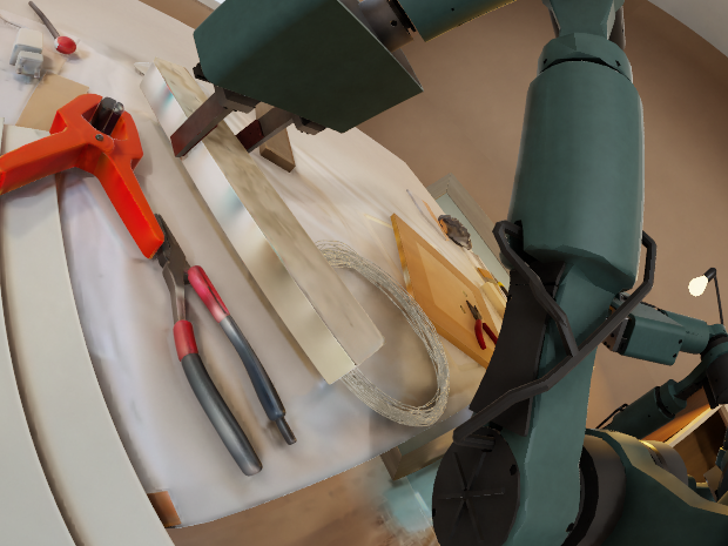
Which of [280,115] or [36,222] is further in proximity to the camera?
[280,115]

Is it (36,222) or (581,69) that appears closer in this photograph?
(581,69)

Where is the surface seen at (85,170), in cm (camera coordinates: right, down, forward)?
(-19.3, -7.1, 20.6)

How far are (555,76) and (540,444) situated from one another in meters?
0.145

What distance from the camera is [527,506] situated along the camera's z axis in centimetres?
9.6

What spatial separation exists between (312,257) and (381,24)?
0.148 meters

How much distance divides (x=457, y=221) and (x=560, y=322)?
90.1 cm

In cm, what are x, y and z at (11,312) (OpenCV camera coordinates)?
(-16.1, 1.8, 11.8)

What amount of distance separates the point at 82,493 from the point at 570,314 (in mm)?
197

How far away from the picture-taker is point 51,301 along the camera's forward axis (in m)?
0.140

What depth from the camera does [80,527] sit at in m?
0.091

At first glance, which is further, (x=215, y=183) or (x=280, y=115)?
(x=280, y=115)

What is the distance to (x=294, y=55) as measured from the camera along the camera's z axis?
16.5cm

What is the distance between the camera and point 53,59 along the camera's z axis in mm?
239

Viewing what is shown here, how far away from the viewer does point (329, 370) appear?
0.689ft

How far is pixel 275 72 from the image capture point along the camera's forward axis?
0.173 m

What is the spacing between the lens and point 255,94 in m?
0.186
